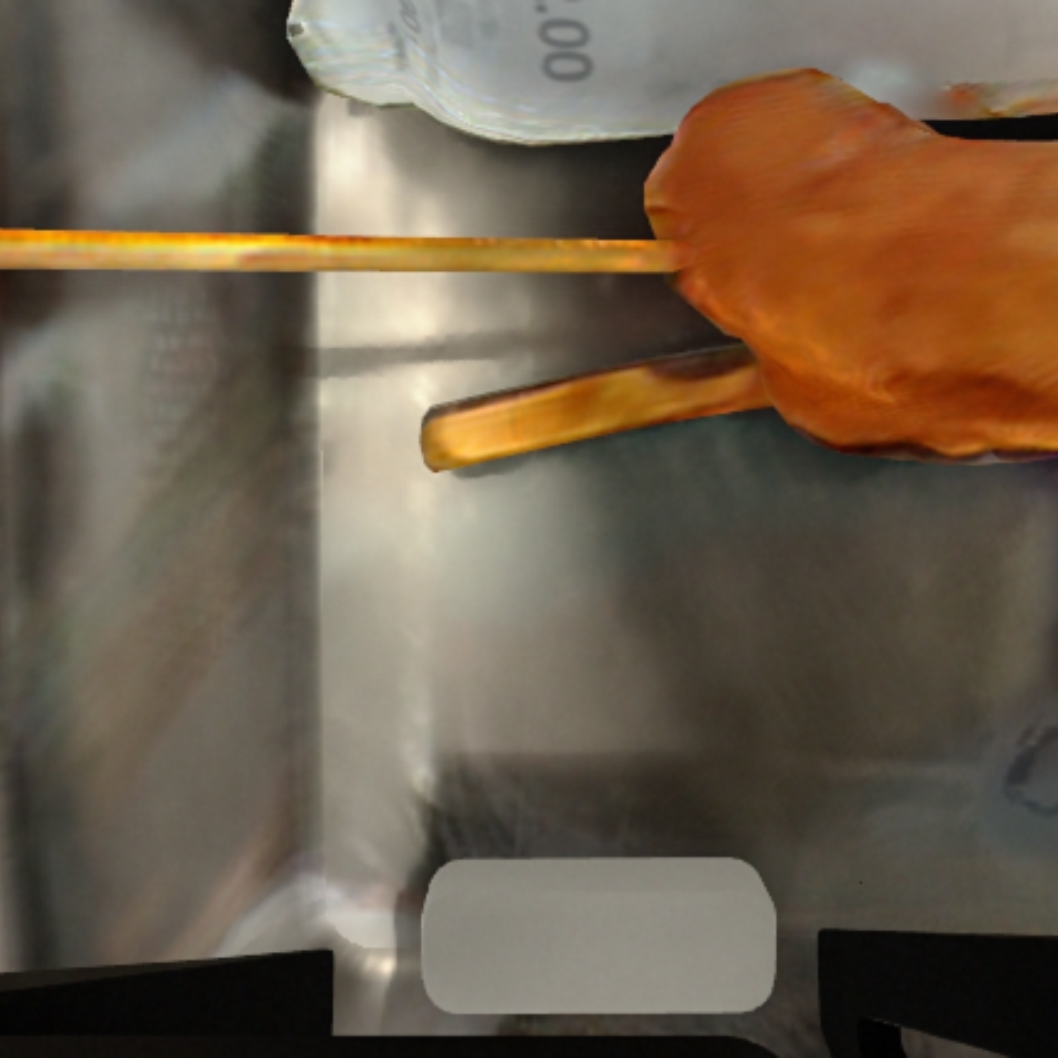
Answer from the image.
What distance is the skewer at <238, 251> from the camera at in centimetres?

It's 8.6 centimeters away.

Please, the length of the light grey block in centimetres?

About 5.7 centimeters.

